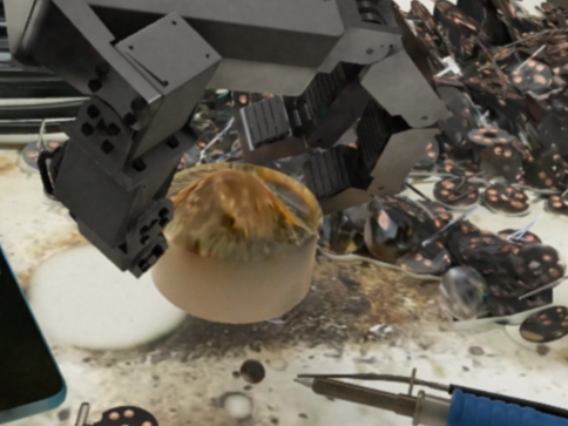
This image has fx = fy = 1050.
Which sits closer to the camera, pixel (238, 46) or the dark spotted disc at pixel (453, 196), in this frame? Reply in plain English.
Comparing pixel (238, 46) and the dark spotted disc at pixel (453, 196), the smaller distance from the camera belongs to pixel (238, 46).
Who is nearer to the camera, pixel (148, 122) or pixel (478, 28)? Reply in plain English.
Comparing how far pixel (148, 122) and pixel (478, 28) are from the camera, the nearer is pixel (148, 122).
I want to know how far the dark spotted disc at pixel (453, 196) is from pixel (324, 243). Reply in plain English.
A string stretched from the dark spotted disc at pixel (453, 196) to pixel (324, 243) would measure 91mm.
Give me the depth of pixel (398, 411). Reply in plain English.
In this image, the depth of pixel (398, 411) is roughly 414mm.
